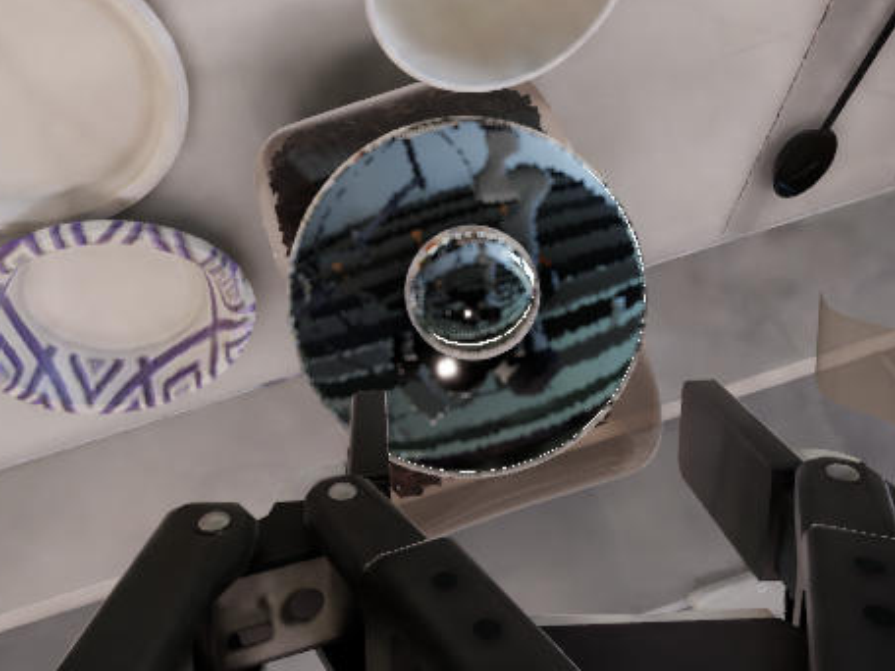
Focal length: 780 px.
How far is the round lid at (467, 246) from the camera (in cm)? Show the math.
True span ≈ 12.6 cm
Opposite edges: (467, 116), (467, 478)
Span in the image = 478 - 116 = 362 px
Depth = focal length * true span / span in the image = 780 * 12.6 / 362 = 27.1 cm
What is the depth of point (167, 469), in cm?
49.6
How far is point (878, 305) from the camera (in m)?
0.49
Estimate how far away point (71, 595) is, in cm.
45.2
